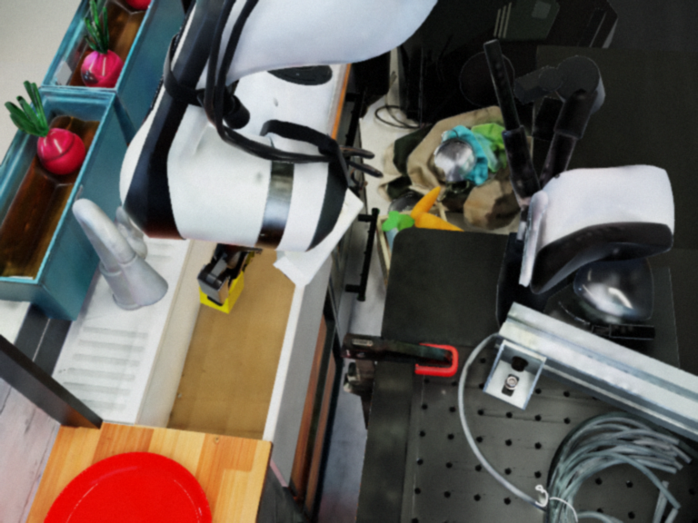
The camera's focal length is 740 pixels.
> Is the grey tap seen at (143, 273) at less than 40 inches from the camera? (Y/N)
Y
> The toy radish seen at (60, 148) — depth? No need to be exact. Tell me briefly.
33 inches or so.
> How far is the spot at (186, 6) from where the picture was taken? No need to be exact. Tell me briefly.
Around 46 inches.
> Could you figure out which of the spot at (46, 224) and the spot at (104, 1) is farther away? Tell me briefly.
The spot at (104, 1), by depth.
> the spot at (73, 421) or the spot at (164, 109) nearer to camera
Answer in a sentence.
The spot at (164, 109) is in front.
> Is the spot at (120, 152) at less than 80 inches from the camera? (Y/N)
Y
